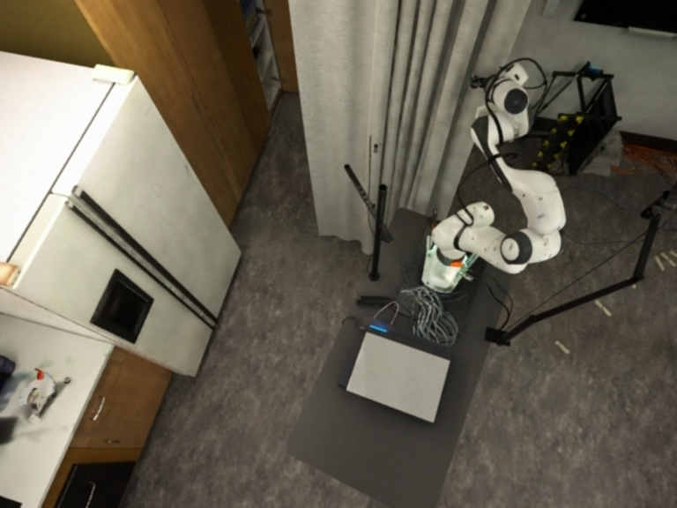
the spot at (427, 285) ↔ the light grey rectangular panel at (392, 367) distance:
1.4 ft
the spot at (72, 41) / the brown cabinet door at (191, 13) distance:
2.1 ft
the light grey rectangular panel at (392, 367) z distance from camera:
5.7 ft
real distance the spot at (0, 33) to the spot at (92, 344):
4.3 ft
